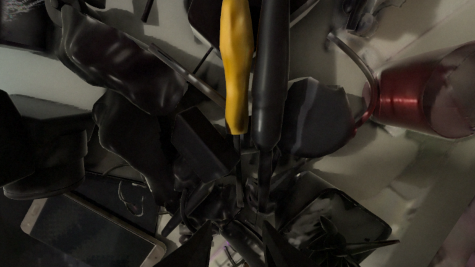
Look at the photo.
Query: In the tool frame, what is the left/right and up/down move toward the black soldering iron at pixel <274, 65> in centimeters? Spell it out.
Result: Three centimetres to the right and eleven centimetres up.
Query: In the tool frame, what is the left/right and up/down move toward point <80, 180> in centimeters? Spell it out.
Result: Fifteen centimetres to the left and one centimetre up.
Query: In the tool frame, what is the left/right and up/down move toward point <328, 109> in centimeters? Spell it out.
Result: Seven centimetres to the right and eight centimetres up.
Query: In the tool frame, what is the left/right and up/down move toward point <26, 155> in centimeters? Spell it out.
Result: Fifteen centimetres to the left and five centimetres up.
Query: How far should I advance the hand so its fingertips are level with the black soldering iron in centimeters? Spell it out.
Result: Two centimetres.
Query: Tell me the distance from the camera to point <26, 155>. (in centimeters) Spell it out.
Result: Thirteen centimetres.
